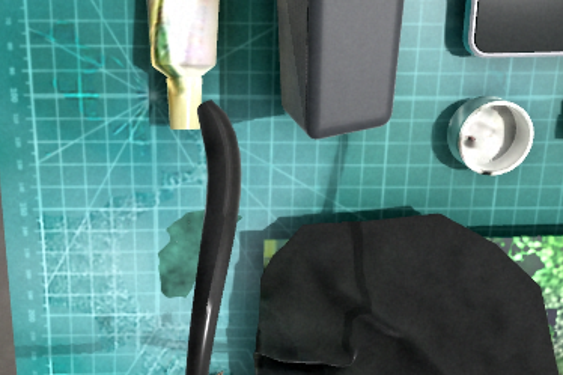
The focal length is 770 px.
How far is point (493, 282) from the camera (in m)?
0.321
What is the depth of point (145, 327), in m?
0.352
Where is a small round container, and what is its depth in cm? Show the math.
Position in the image: (482, 127)
Endpoints: (451, 116), (526, 153)
Size in pixels = sqrt((526 - 451)**2 + (153 - 116)**2) = 84 px
Physical size ~ 3.4 cm
Distance from the camera = focal length * physical size / size in pixels = 770 * 3.4 / 84 = 31.2 cm
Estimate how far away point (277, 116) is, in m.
0.324
